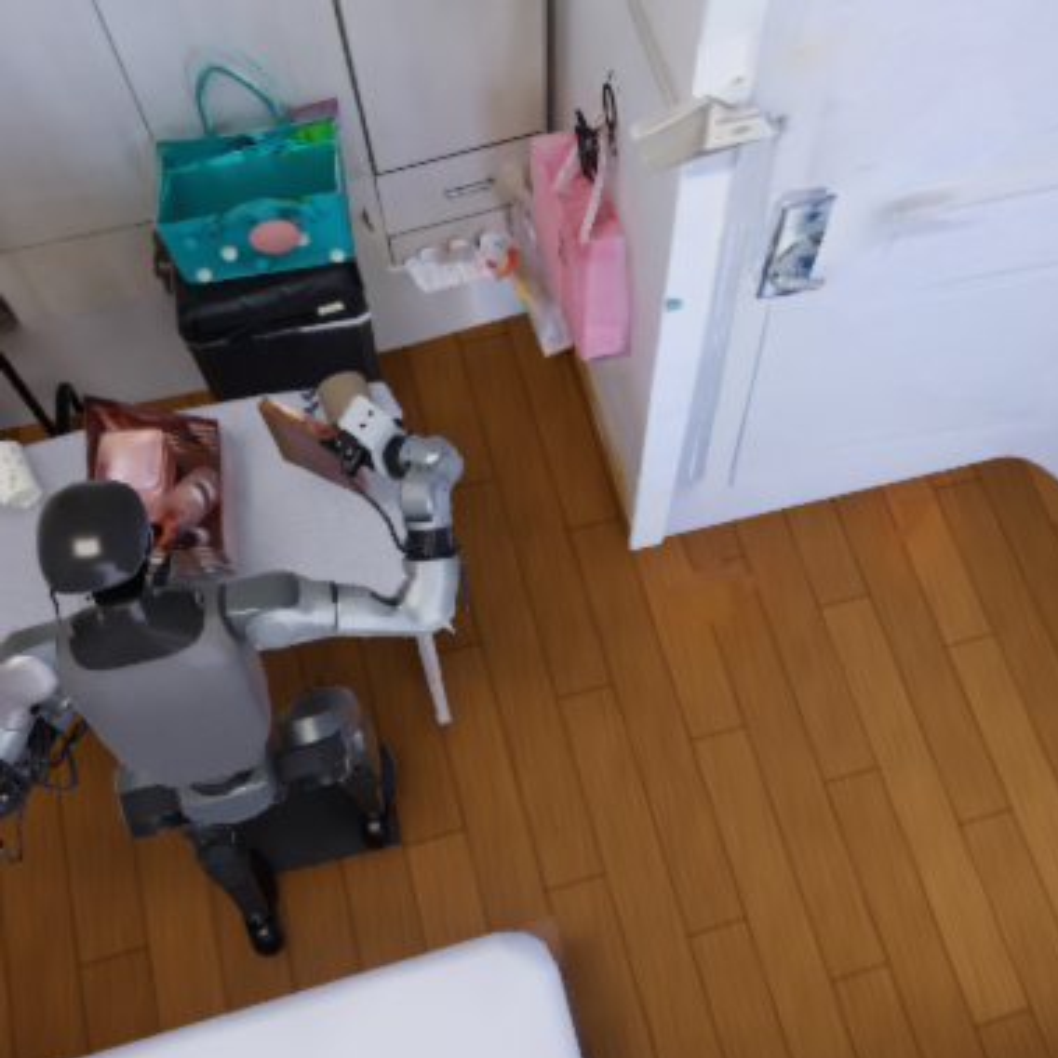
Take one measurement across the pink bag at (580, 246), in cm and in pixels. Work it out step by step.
True size ≈ 41.7 cm
Endpoints: (561, 131), (600, 359)
Size in pixels = √((600 − 561)² + (359 − 131)²) = 231 px
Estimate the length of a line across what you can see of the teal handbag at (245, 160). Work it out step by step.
True size ≈ 34.8 cm
Endpoints: (235, 69), (258, 273)
Size in pixels = √((258 − 235)² + (273 − 69)²) = 205 px
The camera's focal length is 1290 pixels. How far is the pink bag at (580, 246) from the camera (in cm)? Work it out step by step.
Distance = focal length × true size ÷ size in pixels = 1290 × 41.7 ÷ 231 = 232.9 cm
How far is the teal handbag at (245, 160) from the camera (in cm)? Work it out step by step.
Distance = focal length × true size ÷ size in pixels = 1290 × 34.8 ÷ 205 = 219.0 cm
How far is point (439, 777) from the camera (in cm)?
256.7
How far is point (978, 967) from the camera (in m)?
2.53
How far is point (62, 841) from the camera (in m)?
2.43
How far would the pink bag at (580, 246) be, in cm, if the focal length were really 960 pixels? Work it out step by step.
Distance = focal length × true size ÷ size in pixels = 960 × 41.7 ÷ 231 = 173.3 cm
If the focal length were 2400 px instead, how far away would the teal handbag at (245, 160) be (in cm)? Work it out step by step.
Distance = focal length × true size ÷ size in pixels = 2400 × 34.8 ÷ 205 = 407.4 cm
